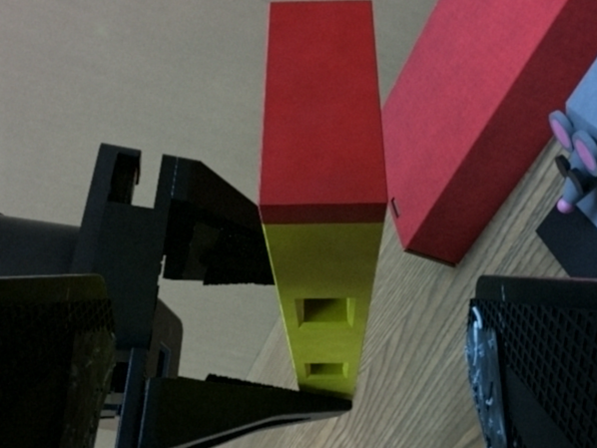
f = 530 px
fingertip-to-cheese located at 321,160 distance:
0.025 m
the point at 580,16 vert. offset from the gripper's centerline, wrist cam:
up by 0.060 m
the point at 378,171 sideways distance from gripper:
right by 0.014 m
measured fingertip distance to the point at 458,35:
0.343 m
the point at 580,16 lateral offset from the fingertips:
right by 0.140 m
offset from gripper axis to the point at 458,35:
right by 0.103 m, up by 0.055 m
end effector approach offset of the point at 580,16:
0.220 m
